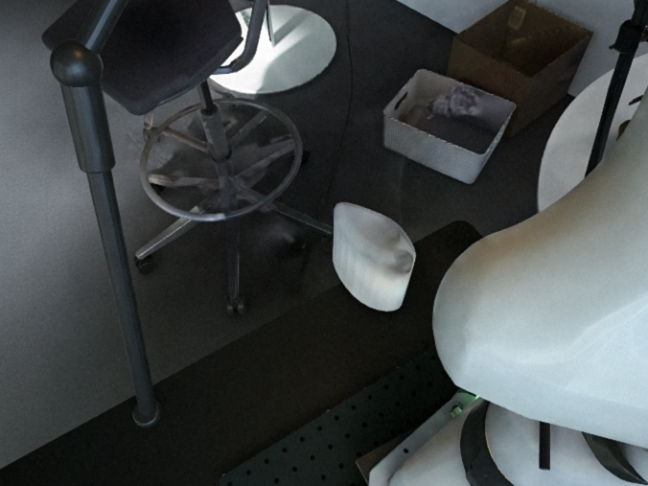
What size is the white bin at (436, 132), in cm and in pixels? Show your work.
True span ~ 40.3 cm
Edge pixels: (391, 99), (496, 145)
Apparent span = sqrt((496 - 391)**2 + (145 - 99)**2) = 115 px
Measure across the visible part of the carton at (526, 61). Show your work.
True span ~ 43.6 cm
Edge pixels: (483, 17), (561, 97)
Apparent span = sqrt((561 - 483)**2 + (97 - 17)**2) = 112 px
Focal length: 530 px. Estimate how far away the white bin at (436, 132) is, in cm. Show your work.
Distance from the camera = focal length * true span / apparent span = 530 * 40.3 / 115 = 185.7 cm
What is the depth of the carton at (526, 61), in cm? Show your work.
Distance from the camera = focal length * true span / apparent span = 530 * 43.6 / 112 = 206.3 cm
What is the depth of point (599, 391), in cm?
26.3
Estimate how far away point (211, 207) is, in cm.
170.2
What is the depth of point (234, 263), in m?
1.626
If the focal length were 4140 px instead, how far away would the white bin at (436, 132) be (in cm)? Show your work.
Distance from the camera = focal length * true span / apparent span = 4140 * 40.3 / 115 = 1450.8 cm
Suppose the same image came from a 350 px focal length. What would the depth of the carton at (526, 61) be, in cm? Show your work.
Distance from the camera = focal length * true span / apparent span = 350 * 43.6 / 112 = 136.2 cm
